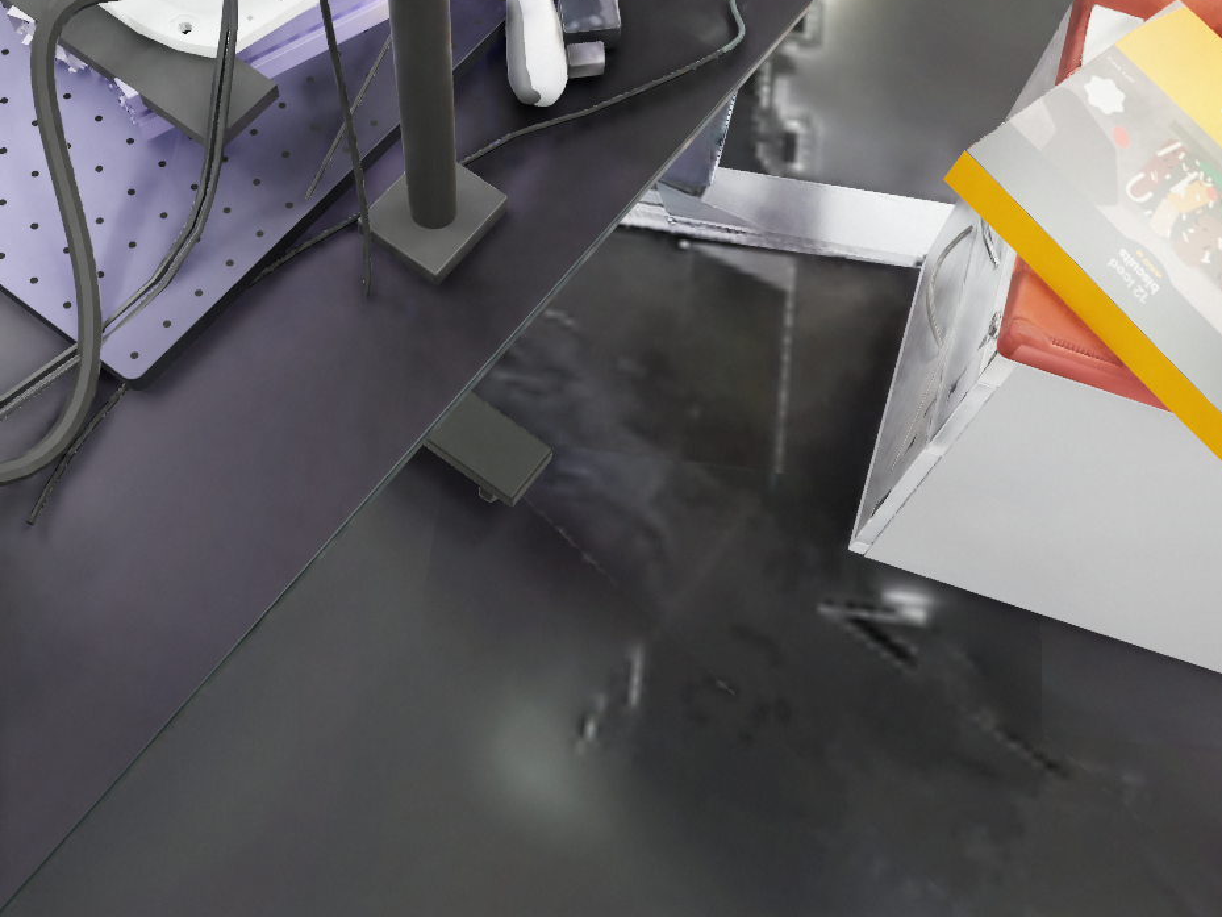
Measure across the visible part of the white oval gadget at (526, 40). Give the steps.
Physical span ≈ 3.5 cm
Opposite edges: (506, 42), (562, 38)
Span in pixels = √((562 − 506)² + (42 − 38)²) = 56 px
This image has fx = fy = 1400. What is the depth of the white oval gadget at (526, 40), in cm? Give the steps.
Depth = focal length × physical span ÷ span in pixels = 1400 × 3.5 ÷ 56 = 87.5 cm
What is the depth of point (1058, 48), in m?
1.257
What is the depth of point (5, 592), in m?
0.730
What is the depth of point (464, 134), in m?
0.873
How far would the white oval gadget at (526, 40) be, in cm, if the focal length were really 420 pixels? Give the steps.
Depth = focal length × physical span ÷ span in pixels = 420 × 3.5 ÷ 56 = 26.2 cm
